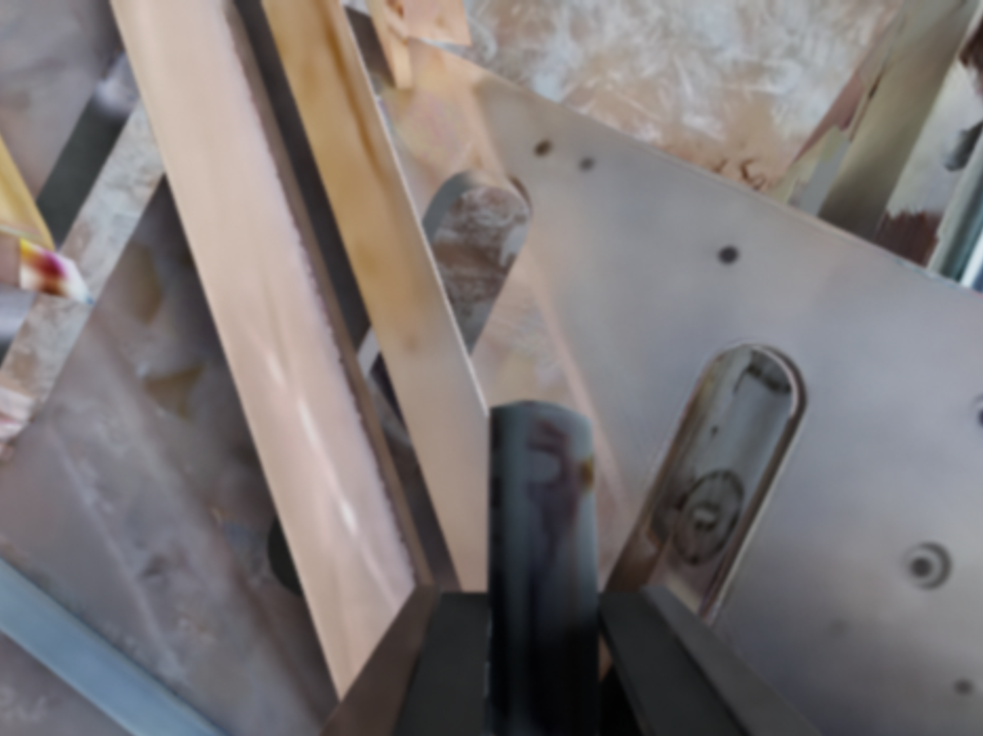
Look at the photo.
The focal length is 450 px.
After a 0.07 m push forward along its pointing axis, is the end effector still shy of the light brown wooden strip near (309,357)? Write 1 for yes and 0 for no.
1
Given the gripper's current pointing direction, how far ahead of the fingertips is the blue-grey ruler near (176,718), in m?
0.102
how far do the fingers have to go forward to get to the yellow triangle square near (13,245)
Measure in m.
0.101
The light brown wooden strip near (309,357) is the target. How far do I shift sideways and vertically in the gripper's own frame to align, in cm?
left: 7.1 / up: 5.3
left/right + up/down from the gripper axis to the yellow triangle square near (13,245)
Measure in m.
left: 0.183 / up: 0.094
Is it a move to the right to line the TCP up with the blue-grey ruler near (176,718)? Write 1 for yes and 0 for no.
0
